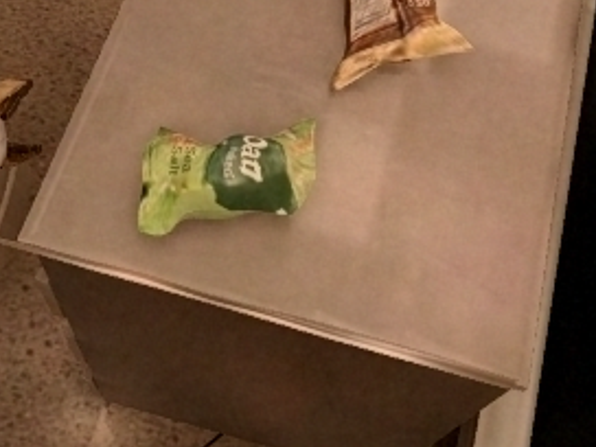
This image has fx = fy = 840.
Input: Q: distance between the green chip bag at pixel column 182, row 172 and the spot at pixel column 211, row 272? Write numbers in words.
Output: one hundred twenty-three millimetres
Input: Nearer to camera: the spot at pixel column 178, row 154, or the spot at pixel column 583, row 117?
Output: the spot at pixel column 178, row 154
Input: Determine the distance from the spot at pixel column 564, row 82 to the spot at pixel column 303, row 235. Write numbers in words.
Output: four hundred forty millimetres
Input: Between the spot at pixel column 84, row 237 and the spot at pixel column 86, row 152, what's the distance? Write numbers in words.
Output: one hundred fourteen millimetres
Input: does the spot at pixel column 564, row 82 sit closer to the lens than the green chip bag at pixel column 182, row 172 does
Output: nope
Input: The spot at pixel column 178, row 154 from the spot at pixel column 583, row 117, distance? Write numbers in words.
Output: nine hundred seventy-five millimetres
Input: Estimate depth: the spot at pixel column 211, row 272. Write numbers in words.
Output: nine hundred ninety-six millimetres
Input: Does the gap between the lens and the spot at pixel column 86, row 152 exceed 500 millimetres?
Output: yep
